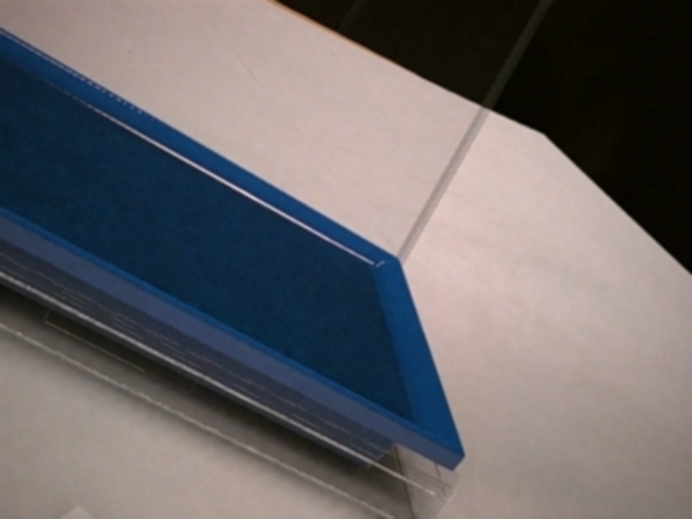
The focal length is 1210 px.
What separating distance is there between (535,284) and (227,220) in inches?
7.77

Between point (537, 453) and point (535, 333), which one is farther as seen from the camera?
point (535, 333)

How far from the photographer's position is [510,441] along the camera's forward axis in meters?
0.294

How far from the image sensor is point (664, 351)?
458mm

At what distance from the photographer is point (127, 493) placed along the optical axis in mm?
183

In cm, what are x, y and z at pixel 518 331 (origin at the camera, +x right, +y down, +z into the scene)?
(5.3, 2.2, 37.2)

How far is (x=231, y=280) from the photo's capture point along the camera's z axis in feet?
0.759

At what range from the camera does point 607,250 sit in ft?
1.795

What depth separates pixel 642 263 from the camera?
0.567m

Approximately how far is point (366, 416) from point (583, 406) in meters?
0.149

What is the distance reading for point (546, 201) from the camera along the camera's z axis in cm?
55.8

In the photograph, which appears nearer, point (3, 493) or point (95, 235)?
point (3, 493)

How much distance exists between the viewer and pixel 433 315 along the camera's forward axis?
33.7 centimetres

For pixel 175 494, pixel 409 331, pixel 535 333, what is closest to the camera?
pixel 175 494

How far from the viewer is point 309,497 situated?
215 millimetres

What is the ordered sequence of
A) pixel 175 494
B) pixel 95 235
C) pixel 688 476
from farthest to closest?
1. pixel 688 476
2. pixel 95 235
3. pixel 175 494

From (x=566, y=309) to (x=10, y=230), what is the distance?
0.879ft

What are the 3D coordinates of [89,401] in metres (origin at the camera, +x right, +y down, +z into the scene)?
(-0.042, 0.023, 0.198)

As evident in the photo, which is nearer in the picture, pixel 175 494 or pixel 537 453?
pixel 175 494

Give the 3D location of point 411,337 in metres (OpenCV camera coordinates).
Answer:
(0.014, 0.017, 0.260)

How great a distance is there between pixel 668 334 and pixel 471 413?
21.4 centimetres

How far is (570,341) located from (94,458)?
0.785ft

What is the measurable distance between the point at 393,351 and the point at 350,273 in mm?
30
